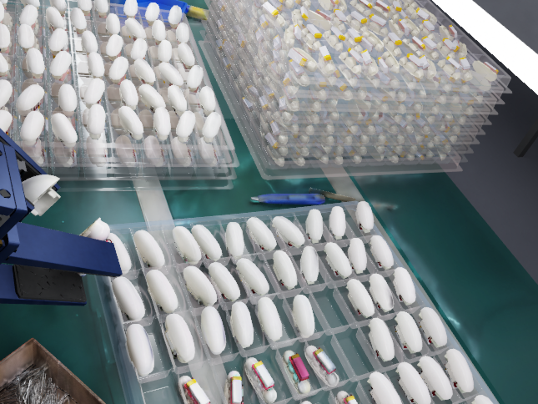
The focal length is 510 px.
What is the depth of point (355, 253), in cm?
77.0
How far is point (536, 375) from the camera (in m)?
0.758
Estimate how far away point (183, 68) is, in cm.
93.4
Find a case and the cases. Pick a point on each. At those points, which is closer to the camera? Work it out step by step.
Case: pixel (137, 356), depth: about 55.8 cm
Cases: pixel (136, 133), depth: about 73.5 cm
Depths: 55.8 < 73.5
Closer to the camera: case
